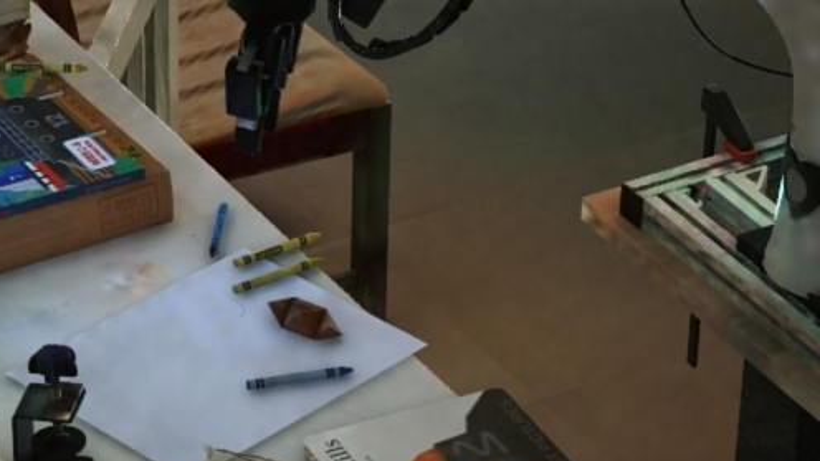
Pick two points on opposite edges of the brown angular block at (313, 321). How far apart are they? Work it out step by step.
Physical span ~ 6.7 cm
Opposite edges: (268, 304), (341, 332)
Span in the image = sqrt((341 - 268)**2 + (332 - 304)**2) = 78 px
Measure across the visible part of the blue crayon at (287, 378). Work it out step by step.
Physical span ~ 9.1 cm
Opposite edges: (246, 385), (353, 369)
Span in the image = sqrt((353 - 246)**2 + (385 - 369)**2) = 108 px
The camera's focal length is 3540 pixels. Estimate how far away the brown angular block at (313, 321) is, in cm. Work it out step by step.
Distance = focal length * physical span / span in the image = 3540 * 6.7 / 78 = 304.1 cm
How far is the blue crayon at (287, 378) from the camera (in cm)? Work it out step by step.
Distance = focal length * physical span / span in the image = 3540 * 9.1 / 108 = 298.3 cm
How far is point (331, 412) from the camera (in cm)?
287.5
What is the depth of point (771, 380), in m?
3.517
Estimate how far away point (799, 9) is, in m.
3.313
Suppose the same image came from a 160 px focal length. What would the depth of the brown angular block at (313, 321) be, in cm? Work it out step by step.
Distance = focal length * physical span / span in the image = 160 * 6.7 / 78 = 13.7 cm
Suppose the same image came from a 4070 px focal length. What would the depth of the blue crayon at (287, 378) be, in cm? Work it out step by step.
Distance = focal length * physical span / span in the image = 4070 * 9.1 / 108 = 342.9 cm
